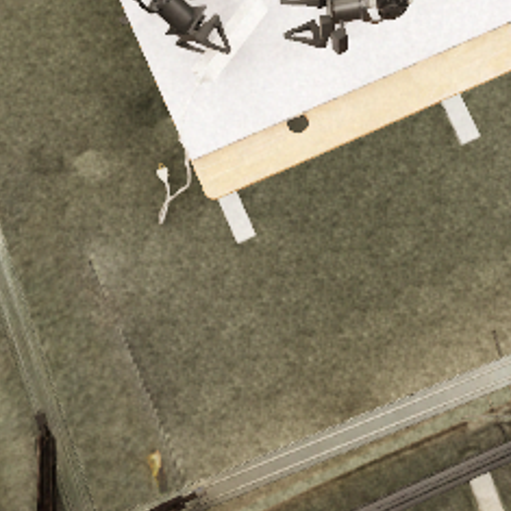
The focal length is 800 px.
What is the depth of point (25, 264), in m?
2.358
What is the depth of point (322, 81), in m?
1.744
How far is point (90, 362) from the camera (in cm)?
232.7
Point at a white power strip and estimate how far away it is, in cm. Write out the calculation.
Position in the image: (238, 20)
Opposite edges: (197, 82), (260, 0)
Size in pixels = sqrt((260 - 197)^2 + (82 - 0)^2) = 103 px
Real size: about 21.2 cm
Distance from the camera = focal length * real size / size in pixels = 800 * 21.2 / 103 = 164.7 cm
